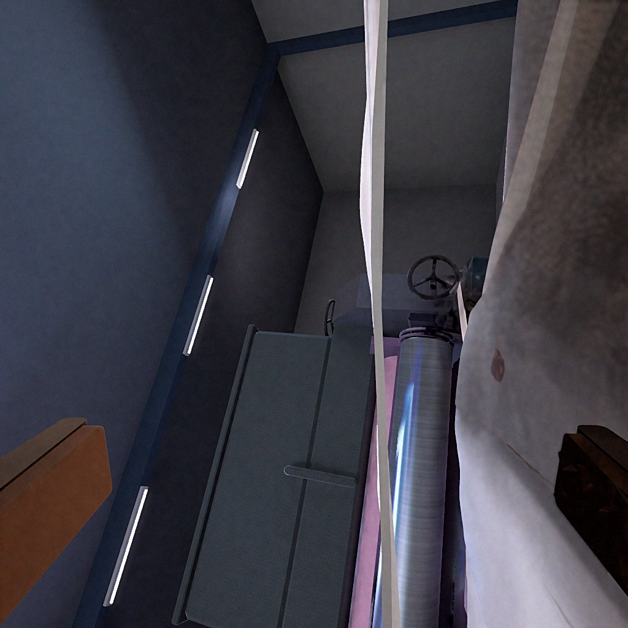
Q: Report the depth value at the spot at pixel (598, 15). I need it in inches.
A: It's 7.2 in away.
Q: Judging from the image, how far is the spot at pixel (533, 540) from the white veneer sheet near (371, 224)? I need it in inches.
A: About 13.2 in.
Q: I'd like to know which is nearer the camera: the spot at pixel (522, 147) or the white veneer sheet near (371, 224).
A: The white veneer sheet near (371, 224) sits closer.
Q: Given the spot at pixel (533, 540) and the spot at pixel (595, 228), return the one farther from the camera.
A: I'd go with the spot at pixel (533, 540).
